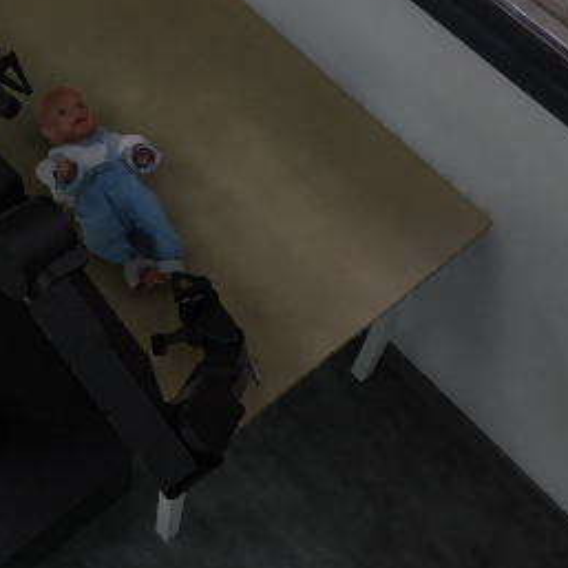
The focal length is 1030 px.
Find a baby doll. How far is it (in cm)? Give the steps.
Location: (102, 191)
Opposite edges: (73, 210), (156, 151)
Apparent span = sqrt((156 - 73)**2 + (210 - 151)**2) = 102 px
Real span ~ 18.9 cm
Depth = focal length * real span / apparent span = 1030 * 18.9 / 102 = 190.9 cm
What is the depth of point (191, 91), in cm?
212.9
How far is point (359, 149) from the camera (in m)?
2.073
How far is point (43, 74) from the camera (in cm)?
213.8
